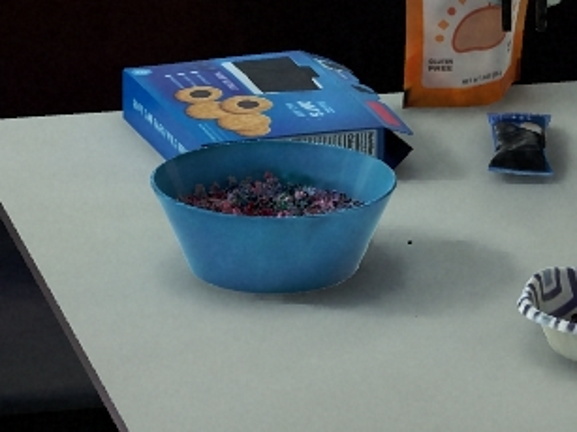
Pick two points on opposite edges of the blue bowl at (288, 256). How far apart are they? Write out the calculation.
Physical span ≈ 15.0 cm
Edge pixels: (167, 217), (379, 217)
Apparent span = 379 - 167 = 212 px
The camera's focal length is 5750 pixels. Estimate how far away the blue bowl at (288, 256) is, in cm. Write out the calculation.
Distance from the camera = focal length × physical span / apparent span = 5750 × 15.0 / 212 = 406.8 cm
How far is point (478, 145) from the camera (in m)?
4.403
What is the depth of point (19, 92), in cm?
499.0
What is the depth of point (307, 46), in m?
5.058
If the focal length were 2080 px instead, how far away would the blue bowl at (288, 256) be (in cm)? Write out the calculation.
Distance from the camera = focal length × physical span / apparent span = 2080 × 15.0 / 212 = 147.2 cm
